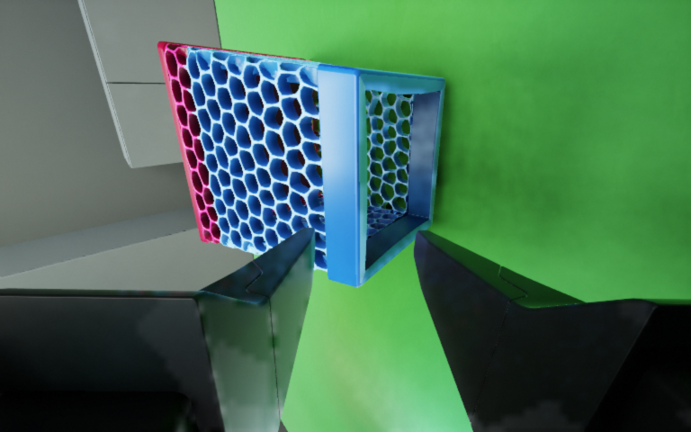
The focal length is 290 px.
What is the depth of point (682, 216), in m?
0.113
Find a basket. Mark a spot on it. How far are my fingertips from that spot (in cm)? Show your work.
Where the fingertips would meet: at (364, 242), depth: about 10.9 cm
Basket: at (228, 149), depth: about 17.2 cm
Ahead = object depth - fingertip depth = 17.2 - 10.9 = 6.3 cm
Right of the fingertips: about -7.5 cm
Down from the fingertips: about -4.9 cm
Total distance = sqrt(ahead^2 + right^2 + down^2) = sqrt(6.3^2 + (-7.5)^2 + (-4.9)^2) = 11.0 cm
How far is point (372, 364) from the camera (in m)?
0.319
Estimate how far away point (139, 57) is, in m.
1.392
